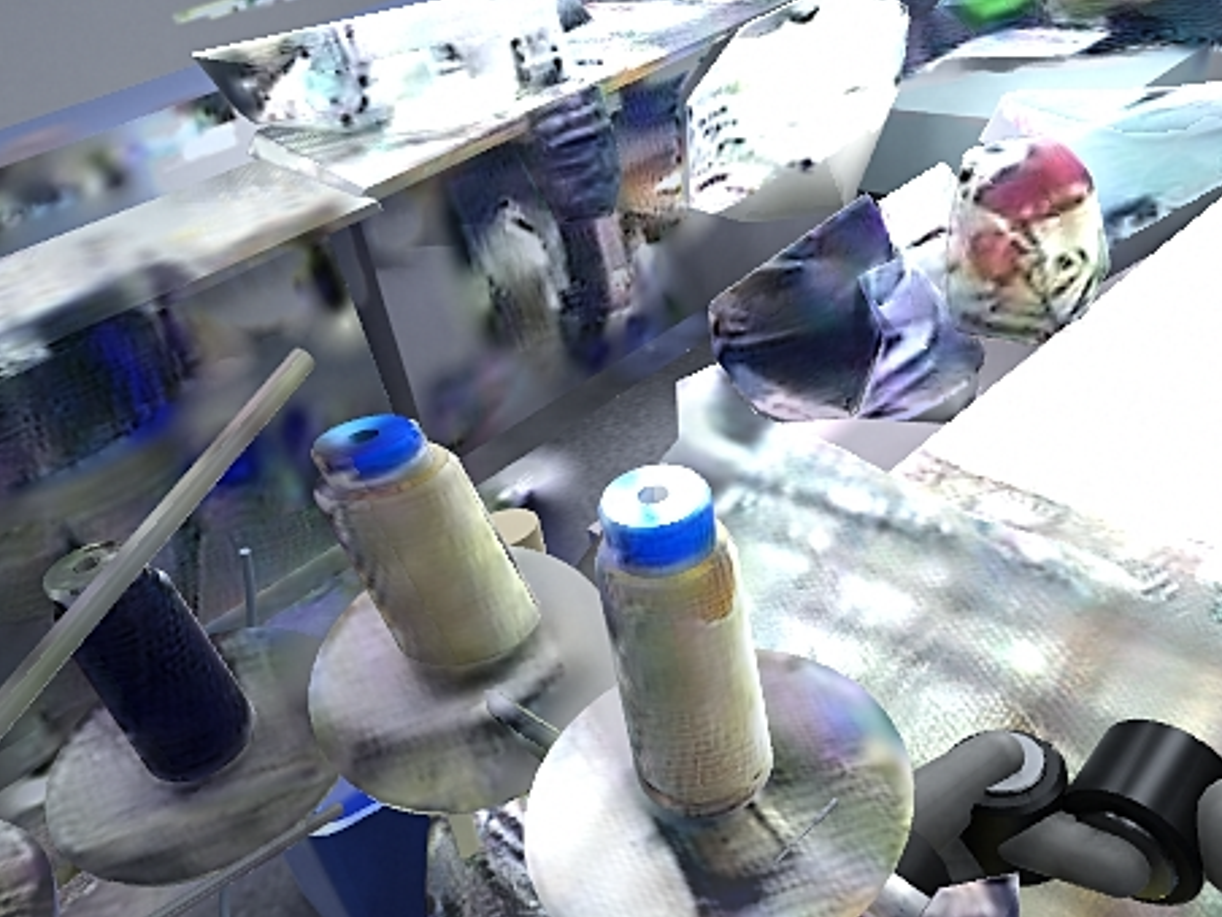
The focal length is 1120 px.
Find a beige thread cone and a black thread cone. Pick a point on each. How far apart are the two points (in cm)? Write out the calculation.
Beige thread cone: pixel (452, 607), depth ≈ 45.0 cm
Black thread cone: pixel (131, 650), depth ≈ 46.3 cm
Offset in the image plane ≈ 13.6 cm
Depth offset = 46.3 − 45.0 = 1.3 cm
Straight-line distance = √(offset in the image plane² + depth offset²) = √(13.6² + 1.3²) = 13.7 cm
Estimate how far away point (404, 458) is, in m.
0.423
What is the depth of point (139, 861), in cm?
46.8
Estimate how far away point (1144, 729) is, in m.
0.516
